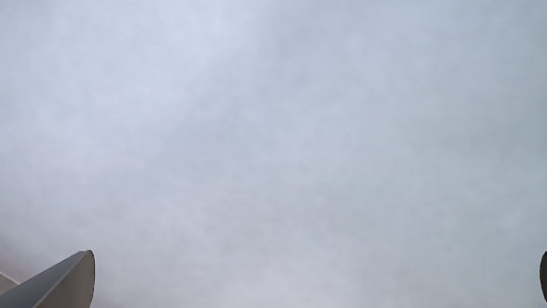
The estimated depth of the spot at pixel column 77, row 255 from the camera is one hundred three millimetres.
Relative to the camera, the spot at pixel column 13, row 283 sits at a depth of six hundred ninety-nine millimetres.
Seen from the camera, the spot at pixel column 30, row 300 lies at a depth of eighty-four millimetres.
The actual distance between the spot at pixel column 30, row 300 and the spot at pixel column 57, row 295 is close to six millimetres.
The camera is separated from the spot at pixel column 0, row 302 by eighty-three millimetres.
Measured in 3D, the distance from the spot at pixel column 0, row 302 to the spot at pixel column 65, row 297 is twelve millimetres.
